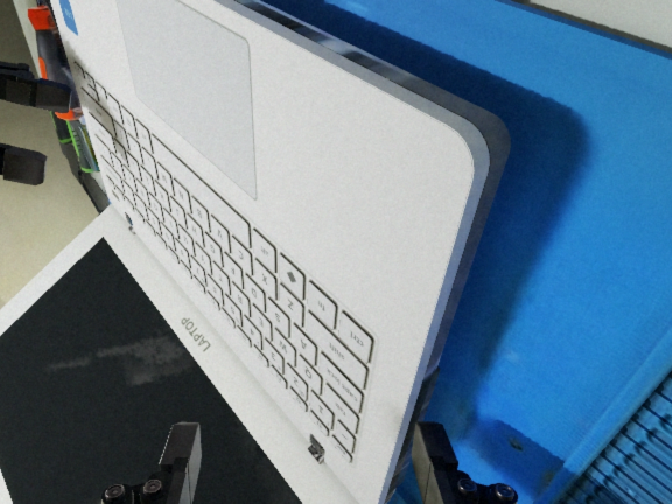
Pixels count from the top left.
How far does point (340, 86) lie from the point of view of this shot? About 0.134 m
Report the point-to-point distance between point (127, 401) and the white keyboard top case at (260, 217). About 0.186 m
How far off is the white keyboard top case at (260, 217) from whoever took this picture? About 0.202 m
How far does point (370, 319) lie from the point of view of this shot? About 0.171 m
Can you tell how much farther the camera is from point (168, 263) than from point (153, 489)? About 0.200 m
Estimate the camera's range to point (247, 14). About 0.156 m
